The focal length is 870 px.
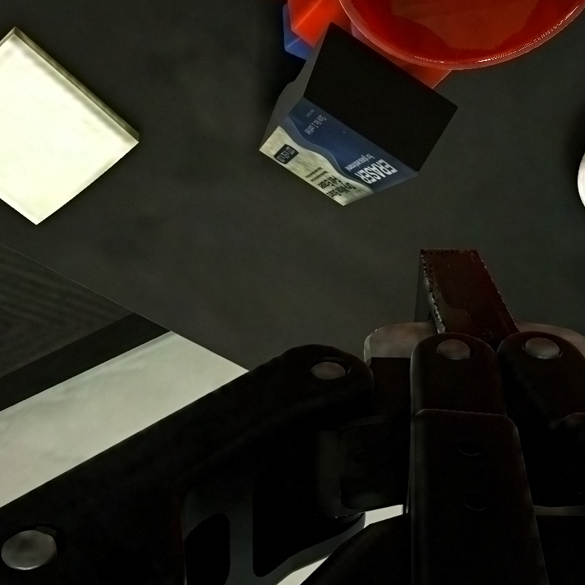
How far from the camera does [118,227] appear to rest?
0.477 metres

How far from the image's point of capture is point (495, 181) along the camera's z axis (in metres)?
0.464

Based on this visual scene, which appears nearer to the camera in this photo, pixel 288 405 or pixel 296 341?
pixel 288 405

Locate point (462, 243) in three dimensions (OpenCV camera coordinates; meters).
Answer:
(0.096, -0.028, 0.493)

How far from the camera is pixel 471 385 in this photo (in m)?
0.115

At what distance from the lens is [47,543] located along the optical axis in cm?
8.7

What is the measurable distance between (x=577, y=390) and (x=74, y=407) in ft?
4.906

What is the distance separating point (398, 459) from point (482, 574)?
1.70 inches

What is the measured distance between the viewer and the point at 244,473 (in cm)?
10.5

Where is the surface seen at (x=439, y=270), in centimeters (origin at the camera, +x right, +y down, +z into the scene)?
(2.6, -0.4, 15.6)

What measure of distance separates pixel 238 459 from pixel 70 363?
158.6 cm

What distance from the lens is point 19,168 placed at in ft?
1.432

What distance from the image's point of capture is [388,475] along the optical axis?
0.402 ft

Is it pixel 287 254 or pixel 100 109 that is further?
pixel 287 254

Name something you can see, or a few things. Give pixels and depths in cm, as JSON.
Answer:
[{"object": "rectangular block", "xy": [360, 125], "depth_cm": 30.3}]

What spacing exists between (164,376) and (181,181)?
40.49 inches

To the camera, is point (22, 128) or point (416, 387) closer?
point (416, 387)

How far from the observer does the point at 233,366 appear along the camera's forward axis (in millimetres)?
1375
